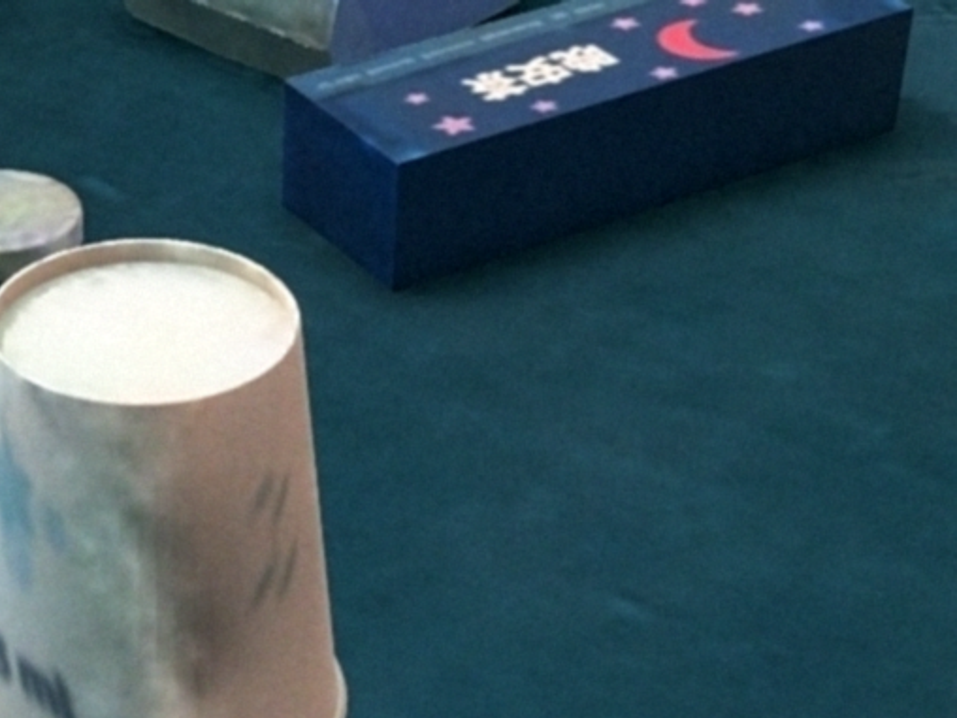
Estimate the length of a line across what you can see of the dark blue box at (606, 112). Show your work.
Physical size ≈ 17.7 cm
Edges: (281, 202), (911, 28)
Apparent size = sqrt((911 - 281)^2 + (202 - 28)^2) = 654 px
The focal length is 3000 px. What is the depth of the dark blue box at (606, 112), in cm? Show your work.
Distance = focal length * physical size / apparent size = 3000 * 17.7 / 654 = 81.2 cm
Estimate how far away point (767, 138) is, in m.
0.788
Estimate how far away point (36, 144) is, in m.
0.803
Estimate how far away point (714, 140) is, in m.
0.777
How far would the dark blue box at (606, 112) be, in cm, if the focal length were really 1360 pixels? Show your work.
Distance = focal length * physical size / apparent size = 1360 * 17.7 / 654 = 36.8 cm
